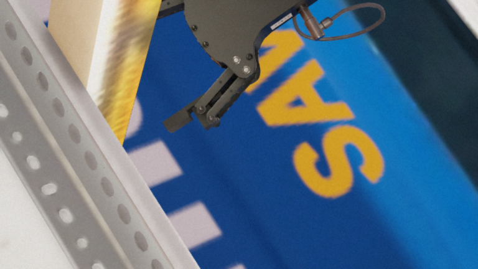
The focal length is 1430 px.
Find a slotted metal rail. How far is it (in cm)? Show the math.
Position in the image: (49, 151)
Edges: (18, 177), (90, 132)
Size in the image = √((90 − 18)² + (177 − 132)²) = 85 px
Physical size ≈ 5.1 cm
Depth = focal length × physical size ÷ size in the image = 1430 × 5.1 ÷ 85 = 85.8 cm
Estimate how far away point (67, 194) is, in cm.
85.7
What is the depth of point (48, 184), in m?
0.86
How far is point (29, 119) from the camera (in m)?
0.87
